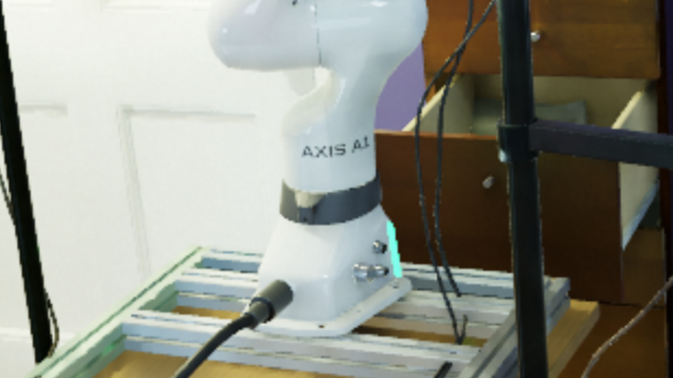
Checking: how far is point (551, 20) from the drawer located at (564, 25)?
Answer:
0.02 m
How long would a straight line from point (654, 53) to point (632, 296) be?
Answer:
0.38 m
What's the depth to the drawer located at (564, 25)?
Answer:
2.76 m
How far is point (136, 341) beyond point (567, 151) as seen from the camera?
Answer:
0.45 m
